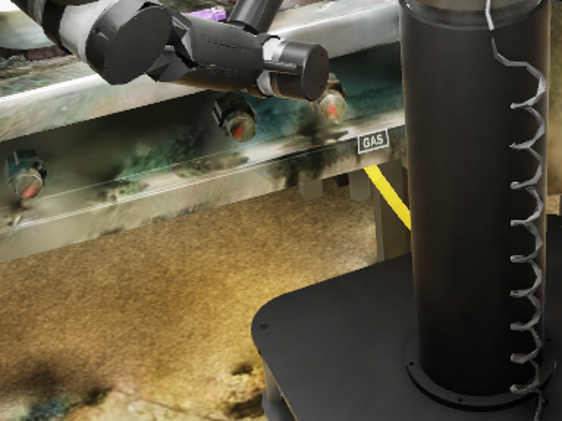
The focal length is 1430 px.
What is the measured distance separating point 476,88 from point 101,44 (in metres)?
0.420

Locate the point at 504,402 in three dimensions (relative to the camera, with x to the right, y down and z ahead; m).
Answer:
(0.290, 0.250, 1.858)

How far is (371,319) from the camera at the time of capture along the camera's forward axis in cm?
202.8

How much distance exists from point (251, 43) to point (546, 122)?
14.01 inches

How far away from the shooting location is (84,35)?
1.455 metres

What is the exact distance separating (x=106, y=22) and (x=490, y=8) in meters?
0.404

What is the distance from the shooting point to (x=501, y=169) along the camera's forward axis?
5.409 ft

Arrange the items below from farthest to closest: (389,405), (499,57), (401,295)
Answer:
(401,295) → (389,405) → (499,57)

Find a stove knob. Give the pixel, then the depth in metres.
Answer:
[236,122], 2.024 metres

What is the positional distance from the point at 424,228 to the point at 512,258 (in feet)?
0.401

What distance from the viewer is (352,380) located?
6.347ft

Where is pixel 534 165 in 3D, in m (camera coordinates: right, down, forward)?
(0.296, -0.053, 1.675)

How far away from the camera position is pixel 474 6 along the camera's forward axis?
1511 mm

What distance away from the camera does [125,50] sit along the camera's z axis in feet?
4.782

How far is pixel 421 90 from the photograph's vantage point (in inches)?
63.63

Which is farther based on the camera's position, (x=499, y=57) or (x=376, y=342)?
(x=376, y=342)

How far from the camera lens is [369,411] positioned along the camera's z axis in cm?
188.6

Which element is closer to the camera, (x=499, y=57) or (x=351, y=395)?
(x=499, y=57)
